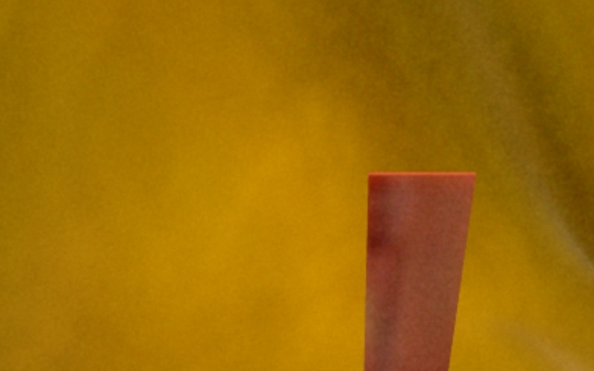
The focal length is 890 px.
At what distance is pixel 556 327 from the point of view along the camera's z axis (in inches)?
6.73

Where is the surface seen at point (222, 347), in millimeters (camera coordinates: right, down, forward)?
(-12, 26, 145)

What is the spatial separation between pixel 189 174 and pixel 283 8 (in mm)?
30

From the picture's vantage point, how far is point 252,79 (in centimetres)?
14.1

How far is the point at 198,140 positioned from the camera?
13.6 centimetres

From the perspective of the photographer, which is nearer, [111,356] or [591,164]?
[591,164]

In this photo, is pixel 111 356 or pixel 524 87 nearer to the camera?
pixel 524 87

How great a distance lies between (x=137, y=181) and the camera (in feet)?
0.421

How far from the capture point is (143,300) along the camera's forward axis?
0.132 metres

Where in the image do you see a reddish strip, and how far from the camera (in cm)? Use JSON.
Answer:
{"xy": [412, 225], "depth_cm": 8.6}

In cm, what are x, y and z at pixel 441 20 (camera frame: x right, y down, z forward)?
(2.1, -2.4, 13.1)

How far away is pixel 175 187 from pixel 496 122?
0.160 ft

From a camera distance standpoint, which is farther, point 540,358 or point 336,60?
point 540,358

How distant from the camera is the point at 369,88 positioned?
0.497 feet

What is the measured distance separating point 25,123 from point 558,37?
0.216 feet

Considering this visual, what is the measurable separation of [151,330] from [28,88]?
1.61 inches

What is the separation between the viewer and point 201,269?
14.0 cm

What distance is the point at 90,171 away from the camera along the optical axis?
122 mm
